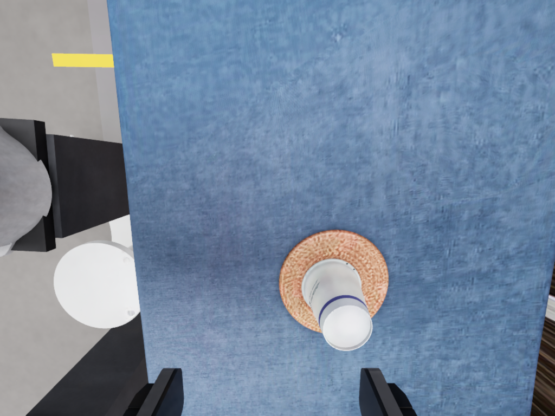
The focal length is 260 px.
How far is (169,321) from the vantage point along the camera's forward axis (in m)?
0.386

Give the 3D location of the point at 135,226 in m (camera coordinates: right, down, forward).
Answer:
(-0.195, 0.026, 0.361)

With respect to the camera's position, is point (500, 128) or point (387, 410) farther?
point (500, 128)

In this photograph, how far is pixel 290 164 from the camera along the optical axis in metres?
0.350

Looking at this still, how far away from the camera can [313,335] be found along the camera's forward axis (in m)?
0.393

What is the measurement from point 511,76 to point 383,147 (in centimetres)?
18.3

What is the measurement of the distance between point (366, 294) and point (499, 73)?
1.111 ft

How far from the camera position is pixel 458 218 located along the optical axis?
36.6cm

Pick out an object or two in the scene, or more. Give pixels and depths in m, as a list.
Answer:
- orange woven coaster (368, 269): 0.371 m

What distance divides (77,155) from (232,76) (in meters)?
0.258

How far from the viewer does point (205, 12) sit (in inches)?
12.51

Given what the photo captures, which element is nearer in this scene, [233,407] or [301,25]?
[301,25]

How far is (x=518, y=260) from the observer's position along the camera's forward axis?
379mm

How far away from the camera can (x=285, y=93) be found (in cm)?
33.5

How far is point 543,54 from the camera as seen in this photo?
0.332 meters

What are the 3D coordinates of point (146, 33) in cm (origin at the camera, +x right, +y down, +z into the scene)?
(-16.0, -21.4, 32.1)

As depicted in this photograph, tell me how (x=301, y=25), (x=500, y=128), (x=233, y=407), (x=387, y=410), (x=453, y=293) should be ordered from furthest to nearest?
(x=233, y=407) → (x=453, y=293) → (x=500, y=128) → (x=301, y=25) → (x=387, y=410)

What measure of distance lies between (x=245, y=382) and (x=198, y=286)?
0.173 metres
